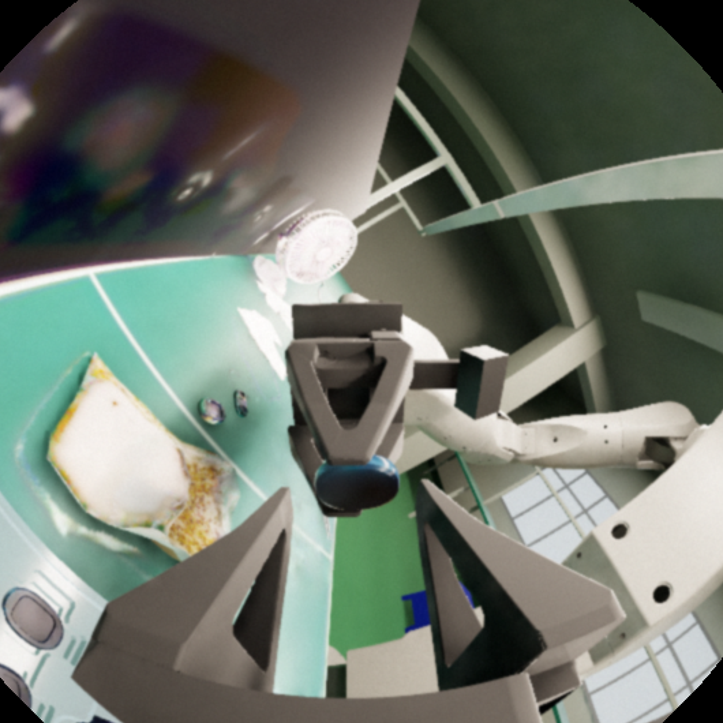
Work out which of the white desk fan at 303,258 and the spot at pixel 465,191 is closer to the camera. The white desk fan at 303,258.
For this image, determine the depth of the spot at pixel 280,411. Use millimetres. 402 millimetres.
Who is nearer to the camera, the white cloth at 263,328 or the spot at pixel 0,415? The spot at pixel 0,415.
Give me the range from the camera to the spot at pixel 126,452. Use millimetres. 133 millimetres.
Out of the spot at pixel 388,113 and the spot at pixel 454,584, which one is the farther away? The spot at pixel 388,113.
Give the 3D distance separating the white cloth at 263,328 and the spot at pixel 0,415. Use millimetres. 415 millimetres.
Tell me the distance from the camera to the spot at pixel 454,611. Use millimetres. 71 millimetres.
